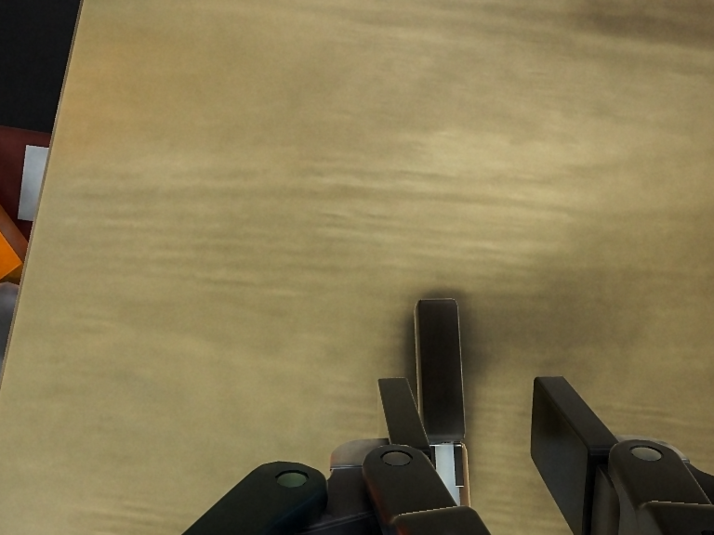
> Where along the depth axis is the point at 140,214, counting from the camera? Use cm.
Its depth is about 22.0 centimeters.
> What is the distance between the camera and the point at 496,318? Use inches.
Somewhere near 8.4 inches.
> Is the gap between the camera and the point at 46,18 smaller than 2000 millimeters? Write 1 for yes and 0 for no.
1
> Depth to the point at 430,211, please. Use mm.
221 millimeters, roughly.
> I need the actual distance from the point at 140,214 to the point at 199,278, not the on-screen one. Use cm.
About 2.9 centimeters, straight-line.
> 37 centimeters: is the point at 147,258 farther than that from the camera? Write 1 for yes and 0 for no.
0
